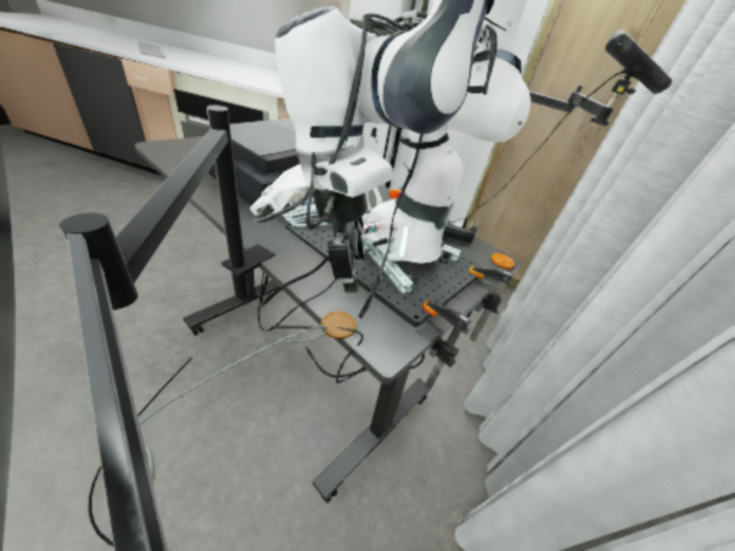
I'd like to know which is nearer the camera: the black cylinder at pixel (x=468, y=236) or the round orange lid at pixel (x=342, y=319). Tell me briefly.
It's the round orange lid.

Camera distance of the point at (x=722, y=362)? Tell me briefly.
It's about 44.1 centimeters away.

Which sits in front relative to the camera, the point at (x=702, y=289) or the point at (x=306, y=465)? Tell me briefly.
The point at (x=702, y=289) is nearer the lens.

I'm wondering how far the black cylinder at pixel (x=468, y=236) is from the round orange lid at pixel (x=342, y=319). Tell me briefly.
About 50.1 centimeters apart.

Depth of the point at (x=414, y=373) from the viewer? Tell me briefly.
Estimated at 159.3 centimeters.

